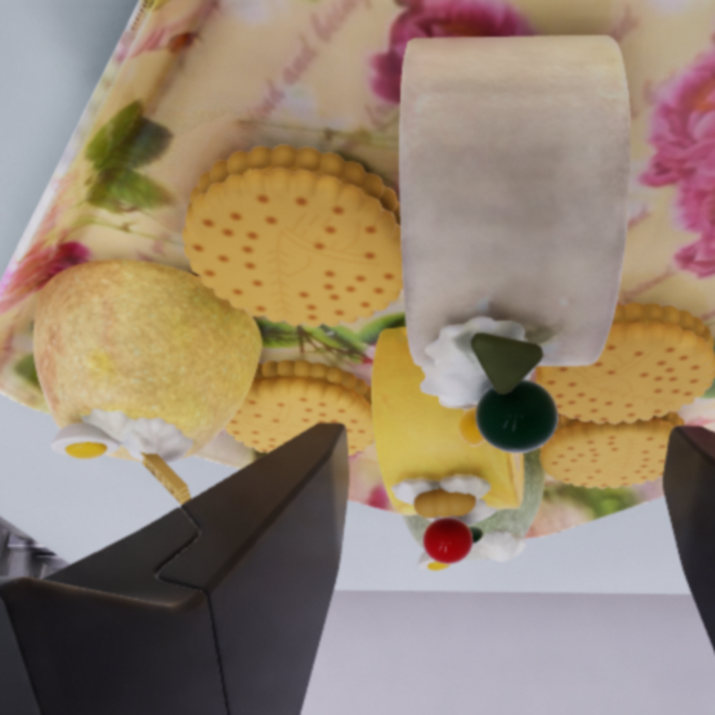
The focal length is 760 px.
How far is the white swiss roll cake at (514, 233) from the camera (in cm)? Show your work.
Physical span ≈ 6.5 cm
Endpoints: (514, 37), (514, 452)
Span in pixels = 452 − 37 = 415 px
Distance from the camera = focal length × physical span ÷ span in pixels = 760 × 6.5 ÷ 415 = 11.9 cm
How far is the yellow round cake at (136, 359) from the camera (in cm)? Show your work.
Physical span ≈ 4.8 cm
Endpoints: (95, 457), (175, 268)
Span in pixels = √((175 − 95)² + (457 − 268)²) = 205 px
Distance from the camera = focal length × physical span ÷ span in pixels = 760 × 4.8 ÷ 205 = 17.8 cm
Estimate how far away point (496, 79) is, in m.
0.114
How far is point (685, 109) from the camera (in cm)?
14.0
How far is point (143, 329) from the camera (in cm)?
17.5
